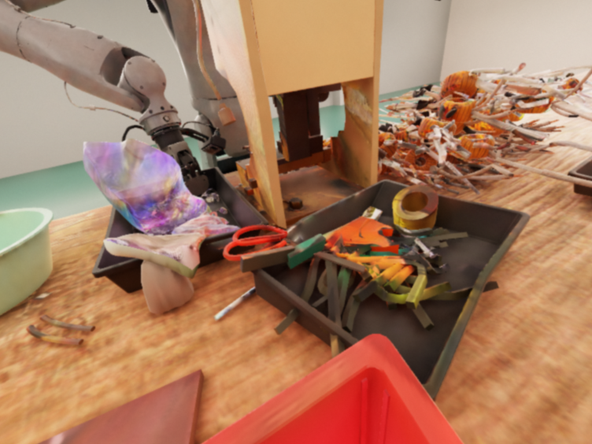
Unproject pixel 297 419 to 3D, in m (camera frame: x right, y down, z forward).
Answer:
(0.000, 0.088, 0.117)

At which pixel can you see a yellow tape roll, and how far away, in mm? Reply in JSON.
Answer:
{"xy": [419, 209], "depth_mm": 457}

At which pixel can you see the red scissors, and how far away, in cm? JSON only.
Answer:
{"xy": [229, 257], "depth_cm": 34.1}

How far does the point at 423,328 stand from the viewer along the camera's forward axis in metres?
0.290

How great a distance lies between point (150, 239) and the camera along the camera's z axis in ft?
1.143

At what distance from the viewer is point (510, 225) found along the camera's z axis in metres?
0.390

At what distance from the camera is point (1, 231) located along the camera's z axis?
19.34 inches

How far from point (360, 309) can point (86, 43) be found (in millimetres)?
661

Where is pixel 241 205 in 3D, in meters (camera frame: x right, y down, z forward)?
(-0.109, -0.032, 0.519)

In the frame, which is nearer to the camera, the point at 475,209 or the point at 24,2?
the point at 475,209

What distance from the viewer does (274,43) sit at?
376mm

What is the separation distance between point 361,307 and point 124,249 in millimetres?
292

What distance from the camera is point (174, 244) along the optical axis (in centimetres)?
35.1

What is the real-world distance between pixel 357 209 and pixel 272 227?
0.180 metres

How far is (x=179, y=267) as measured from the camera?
328 millimetres

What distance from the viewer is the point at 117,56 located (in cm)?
52.2

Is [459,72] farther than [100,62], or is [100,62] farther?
[459,72]

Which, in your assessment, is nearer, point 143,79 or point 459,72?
point 143,79

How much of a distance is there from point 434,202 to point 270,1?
367 millimetres
